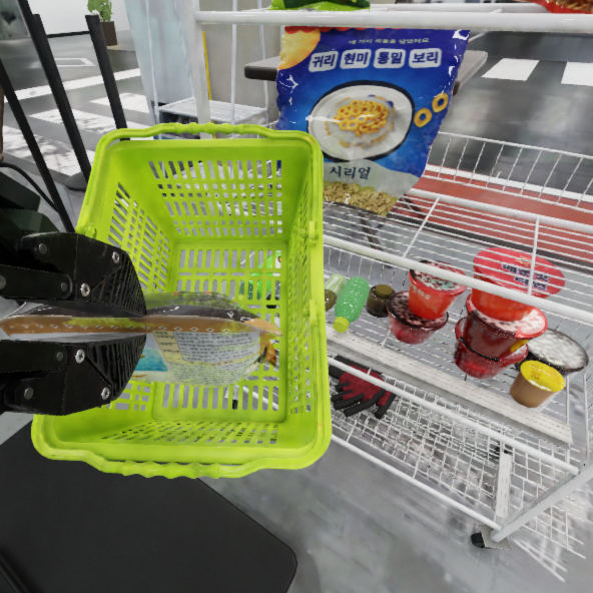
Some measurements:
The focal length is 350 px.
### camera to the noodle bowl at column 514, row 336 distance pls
0.578 meters from the camera.

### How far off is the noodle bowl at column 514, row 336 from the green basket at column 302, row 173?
0.419 meters or so.

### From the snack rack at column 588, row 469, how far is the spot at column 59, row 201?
roughly 1.688 meters

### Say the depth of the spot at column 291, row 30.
0.575 meters from the camera.

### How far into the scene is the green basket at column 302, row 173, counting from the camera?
Maybe 0.434 meters.

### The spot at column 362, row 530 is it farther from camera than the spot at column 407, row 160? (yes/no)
Yes

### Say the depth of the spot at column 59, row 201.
Roughly 1.307 meters.

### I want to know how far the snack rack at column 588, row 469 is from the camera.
It's 0.556 meters away.

